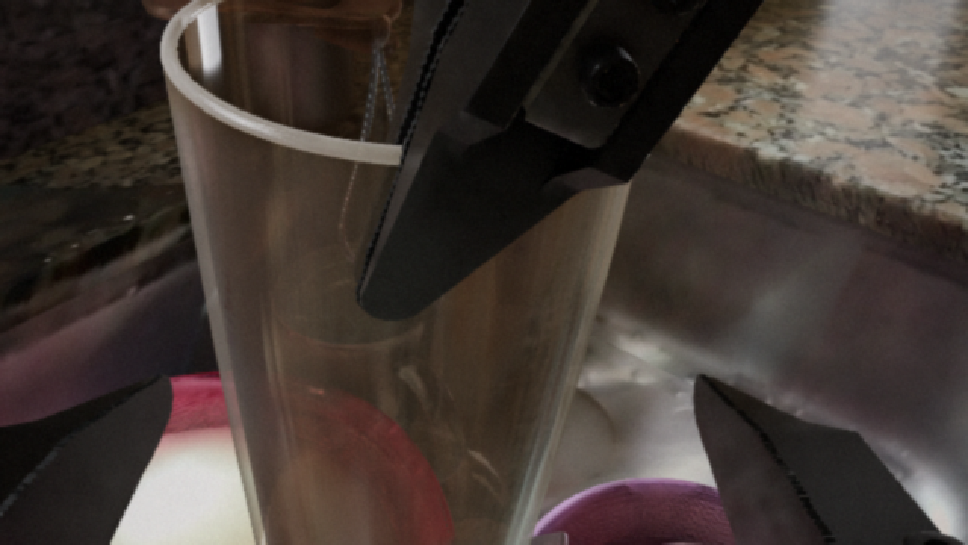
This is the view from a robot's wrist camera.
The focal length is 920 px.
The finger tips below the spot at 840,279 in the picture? yes
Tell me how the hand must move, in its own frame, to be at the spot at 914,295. right: 20.2 cm, down: 6.9 cm, forward: 24.7 cm
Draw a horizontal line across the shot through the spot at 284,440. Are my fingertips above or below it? above
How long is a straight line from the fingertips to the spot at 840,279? 32.9 cm
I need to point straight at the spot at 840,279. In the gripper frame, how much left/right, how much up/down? right: 17.7 cm, down: 6.8 cm
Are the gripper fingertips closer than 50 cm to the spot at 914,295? yes
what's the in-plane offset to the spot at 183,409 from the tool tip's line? left: 11.6 cm, down: 10.3 cm
